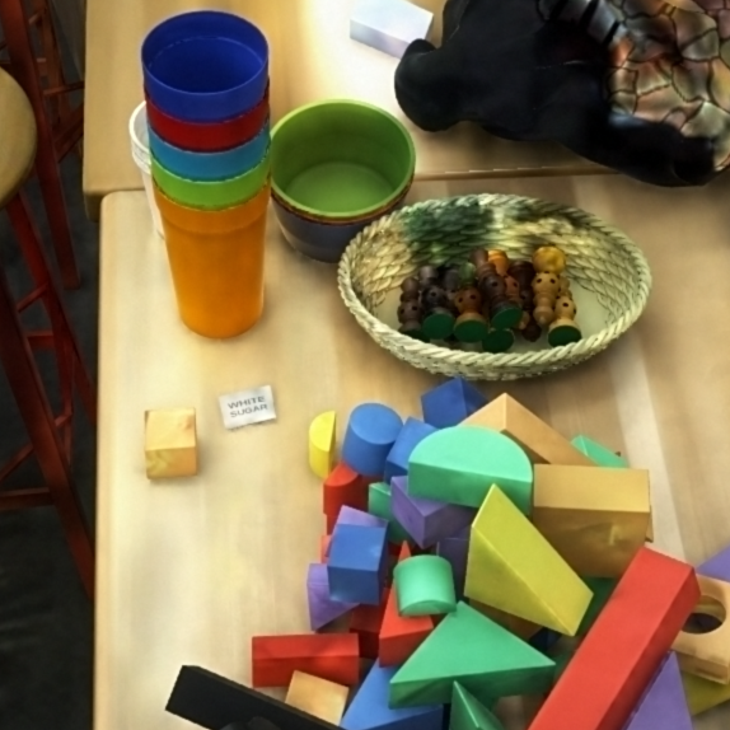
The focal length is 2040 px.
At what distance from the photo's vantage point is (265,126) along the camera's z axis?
145.0 cm

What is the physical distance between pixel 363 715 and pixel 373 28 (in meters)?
0.729

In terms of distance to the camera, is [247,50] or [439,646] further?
[247,50]

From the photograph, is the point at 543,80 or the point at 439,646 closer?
the point at 439,646

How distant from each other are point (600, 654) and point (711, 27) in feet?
1.899

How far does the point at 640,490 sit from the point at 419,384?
293 millimetres

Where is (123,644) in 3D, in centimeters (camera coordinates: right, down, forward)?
(-16.6, 19.3, 140.4)

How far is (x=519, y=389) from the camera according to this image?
5.118ft

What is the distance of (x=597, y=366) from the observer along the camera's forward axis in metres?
1.576

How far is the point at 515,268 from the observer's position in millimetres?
1606

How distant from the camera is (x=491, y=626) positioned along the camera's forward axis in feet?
4.224

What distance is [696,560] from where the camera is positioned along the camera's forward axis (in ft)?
4.785

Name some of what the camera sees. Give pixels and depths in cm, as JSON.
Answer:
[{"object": "green bowl", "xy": [377, 151], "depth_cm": 168.1}, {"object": "long red block", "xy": [612, 679], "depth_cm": 125.6}, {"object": "tan block", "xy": [167, 424], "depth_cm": 148.6}]

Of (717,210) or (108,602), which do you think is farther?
(717,210)

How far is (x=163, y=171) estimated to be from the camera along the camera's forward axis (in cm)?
146.0

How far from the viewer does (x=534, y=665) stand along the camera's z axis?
4.170 ft

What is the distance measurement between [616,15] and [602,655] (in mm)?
589

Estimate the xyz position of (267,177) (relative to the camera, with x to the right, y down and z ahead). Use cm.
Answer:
(-7.3, -14.0, 152.0)
